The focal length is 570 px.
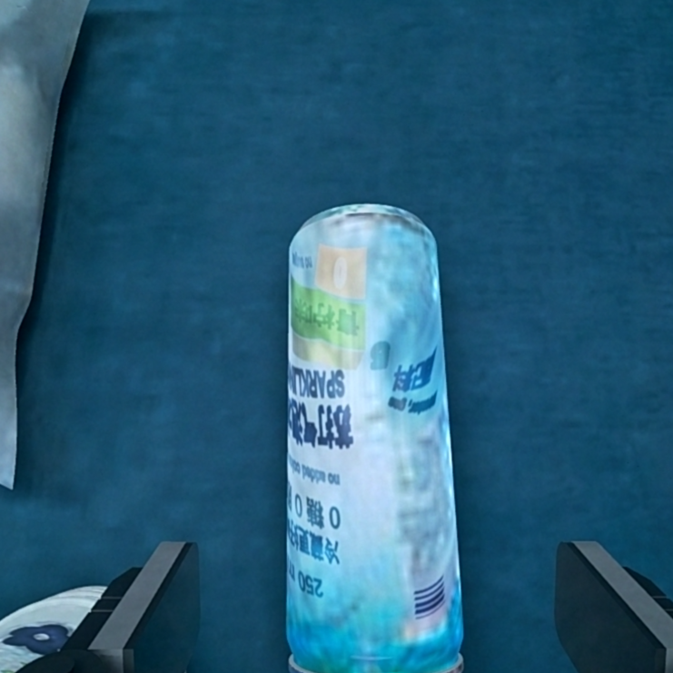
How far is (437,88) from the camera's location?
0.268 metres

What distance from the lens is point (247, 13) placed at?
0.281 m

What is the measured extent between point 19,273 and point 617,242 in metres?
0.245

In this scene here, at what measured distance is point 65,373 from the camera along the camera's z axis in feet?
0.759

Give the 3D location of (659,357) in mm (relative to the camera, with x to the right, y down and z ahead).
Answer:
(131, 8, 232)

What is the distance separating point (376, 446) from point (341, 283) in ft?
0.173

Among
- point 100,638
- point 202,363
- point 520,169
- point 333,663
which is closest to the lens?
point 100,638

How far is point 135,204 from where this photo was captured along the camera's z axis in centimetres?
25.2

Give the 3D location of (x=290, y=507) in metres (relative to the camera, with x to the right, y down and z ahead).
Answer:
(-0.015, 0.054, 0.181)

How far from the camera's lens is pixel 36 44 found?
0.793 feet

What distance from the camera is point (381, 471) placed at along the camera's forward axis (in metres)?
0.166

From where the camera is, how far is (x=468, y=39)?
276 mm

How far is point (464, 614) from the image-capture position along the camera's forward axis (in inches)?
8.11

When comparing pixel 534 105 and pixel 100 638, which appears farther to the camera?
pixel 534 105

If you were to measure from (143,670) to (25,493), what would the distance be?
0.520 ft

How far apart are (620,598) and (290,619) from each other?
0.347 ft

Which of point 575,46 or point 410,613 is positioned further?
point 575,46
